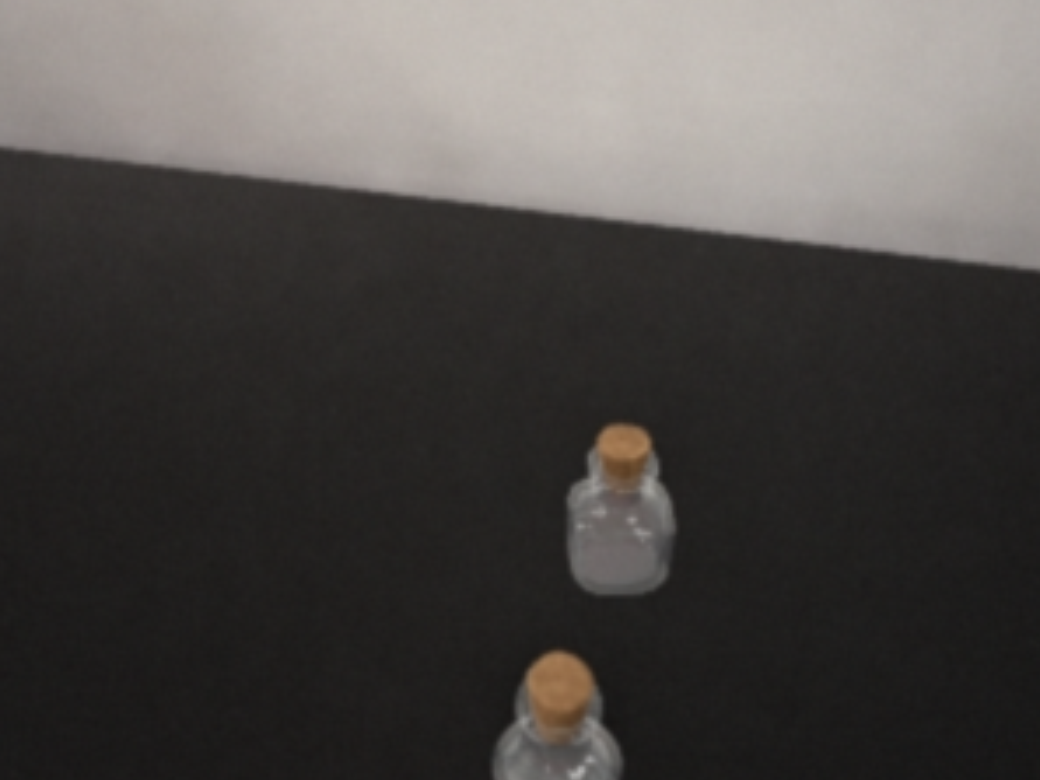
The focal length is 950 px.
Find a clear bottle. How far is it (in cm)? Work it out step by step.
Location: (607, 547)
Endpoints: (568, 521), (672, 521)
Apparent size = 672 - 568 = 104 px
Actual size ≈ 1.6 cm
Depth = focal length * actual size / apparent size = 950 * 1.6 / 104 = 14.6 cm
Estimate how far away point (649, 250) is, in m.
0.244
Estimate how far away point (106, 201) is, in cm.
27.8
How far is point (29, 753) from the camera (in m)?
0.133
